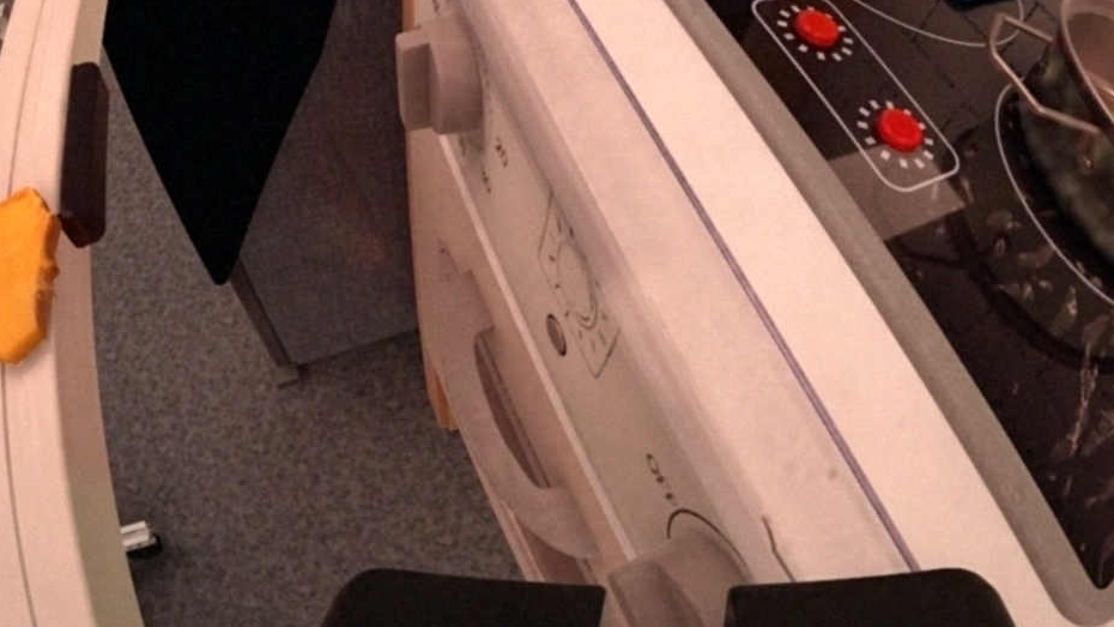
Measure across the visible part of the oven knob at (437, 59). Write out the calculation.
True size ≈ 3.9 cm
Edges: (435, 16), (443, 135)
Apparent size = √((443 − 435)² + (135 − 16)²) = 119 px
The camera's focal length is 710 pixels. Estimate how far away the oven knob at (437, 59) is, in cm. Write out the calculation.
Depth = focal length × true size ÷ apparent size = 710 × 3.9 ÷ 119 = 23.3 cm
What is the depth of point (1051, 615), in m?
0.109
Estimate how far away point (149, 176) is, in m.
0.773
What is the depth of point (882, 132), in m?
0.163
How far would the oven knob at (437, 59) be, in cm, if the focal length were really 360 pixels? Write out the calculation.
Depth = focal length × true size ÷ apparent size = 360 × 3.9 ÷ 119 = 11.8 cm
